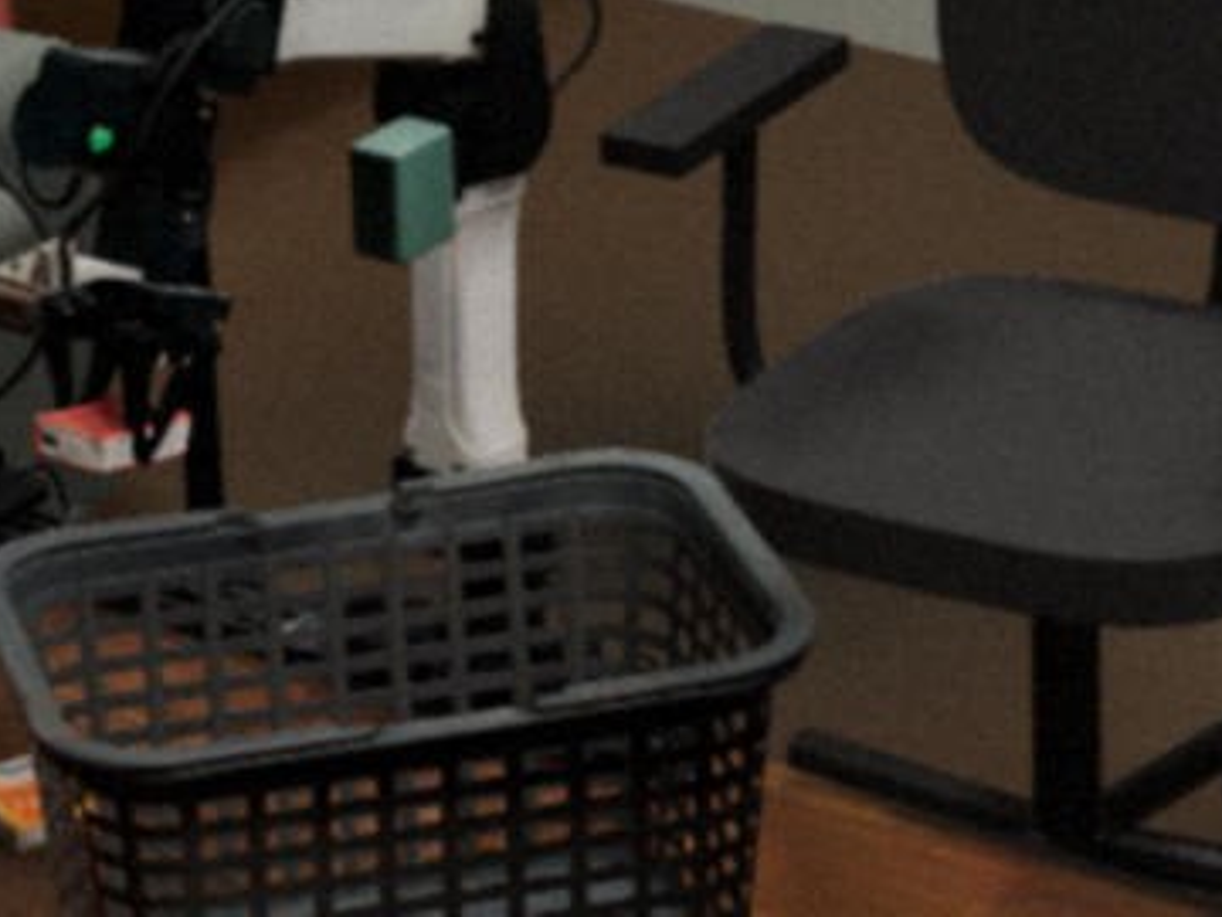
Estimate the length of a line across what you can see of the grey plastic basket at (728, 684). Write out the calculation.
Real size ~ 42.0 cm
Opposite edges: (6, 682), (779, 682)
Apparent size = 779 - 6 = 773 px
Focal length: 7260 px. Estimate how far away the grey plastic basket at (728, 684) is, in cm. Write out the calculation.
Distance = focal length * real size / apparent size = 7260 * 42.0 / 773 = 394.5 cm
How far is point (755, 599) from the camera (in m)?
4.029
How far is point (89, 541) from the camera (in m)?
4.130
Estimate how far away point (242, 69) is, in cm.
414.7
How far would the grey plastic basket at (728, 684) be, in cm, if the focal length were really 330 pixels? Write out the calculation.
Distance = focal length * real size / apparent size = 330 * 42.0 / 773 = 17.9 cm
